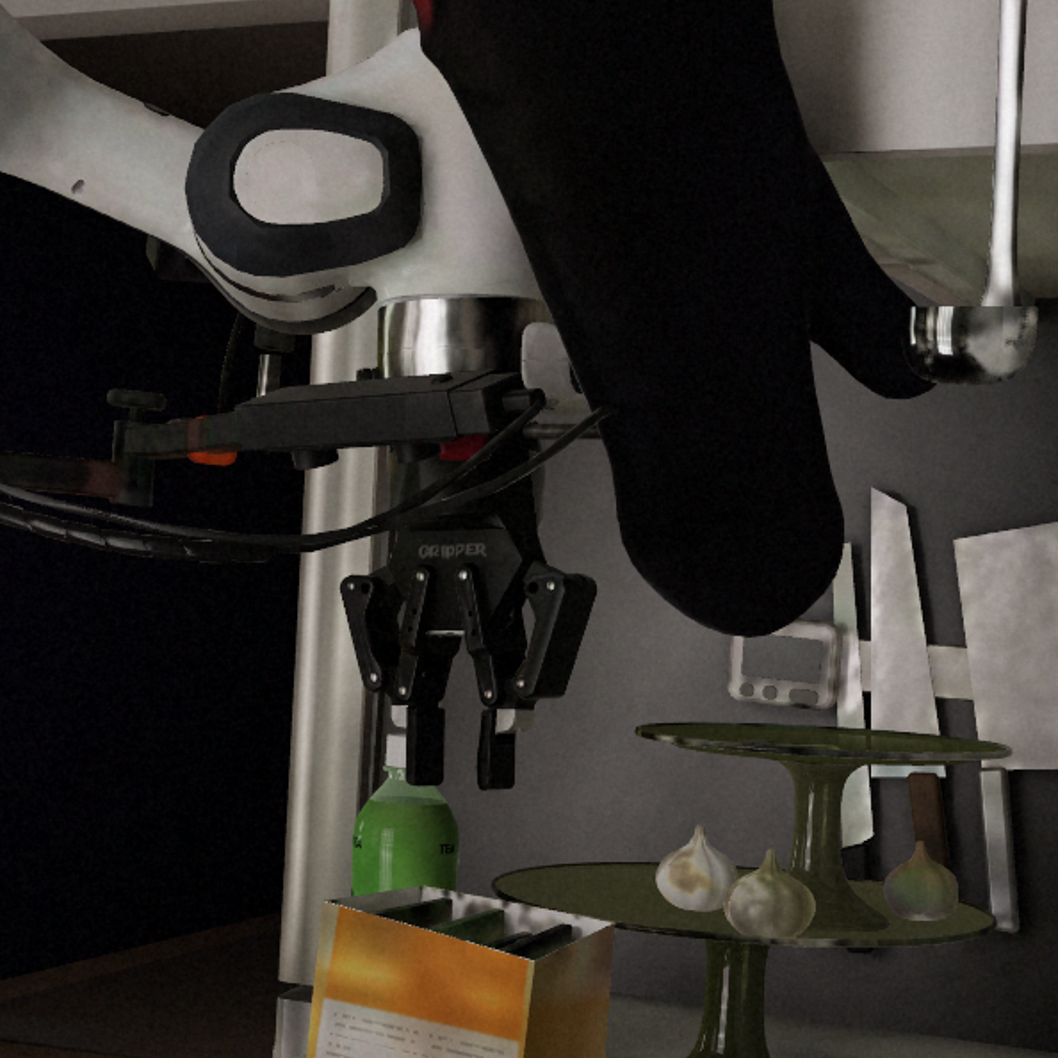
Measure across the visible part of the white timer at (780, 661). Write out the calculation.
Real size ≈ 8.0 cm
Endpoints: (728, 658), (840, 666)
Size in the image = √((840 − 728)² + (666 − 658)²) = 112 px
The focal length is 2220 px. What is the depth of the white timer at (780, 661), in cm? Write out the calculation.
Distance from the camera = focal length × real size ÷ size in the image = 2220 × 8.0 ÷ 112 = 158.6 cm
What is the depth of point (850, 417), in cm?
159.8
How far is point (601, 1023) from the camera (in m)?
1.085
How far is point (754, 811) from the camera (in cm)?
162.3
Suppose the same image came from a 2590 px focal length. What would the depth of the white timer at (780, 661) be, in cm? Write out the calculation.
Distance from the camera = focal length × real size ÷ size in the image = 2590 × 8.0 ÷ 112 = 185.0 cm
